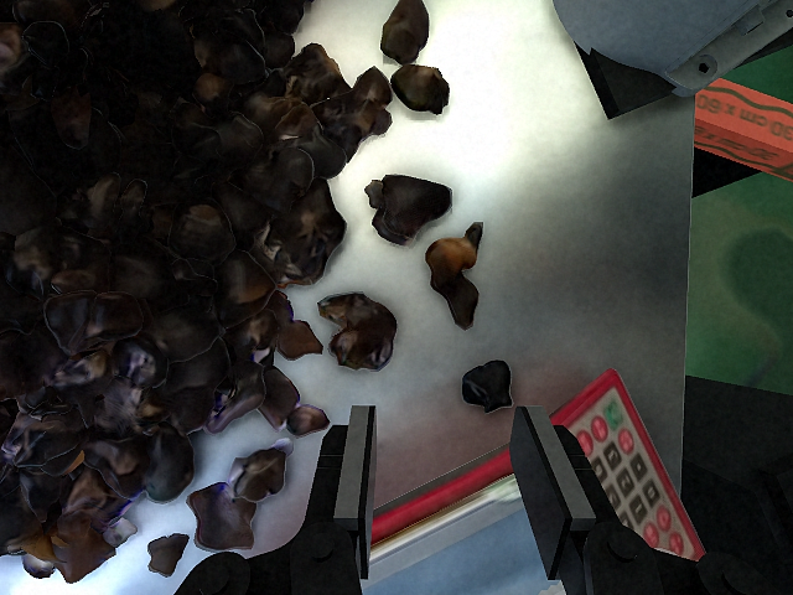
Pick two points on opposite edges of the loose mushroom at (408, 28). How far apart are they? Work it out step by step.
Physical span ≈ 5.0 cm
Edge pixels: (390, 58), (424, 3)
Span in pixels = √((424 - 390)² + (58 - 3)²) = 65 px
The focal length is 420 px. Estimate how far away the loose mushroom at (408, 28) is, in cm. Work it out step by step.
Distance = focal length · physical span / span in pixels = 420 · 5.0 / 65 = 32.3 cm
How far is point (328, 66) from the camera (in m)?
0.306
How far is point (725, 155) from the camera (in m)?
0.571
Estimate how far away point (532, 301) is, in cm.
32.1
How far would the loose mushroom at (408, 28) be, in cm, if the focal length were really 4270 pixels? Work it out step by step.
Distance = focal length · physical span / span in pixels = 4270 · 5.0 / 65 = 328.5 cm
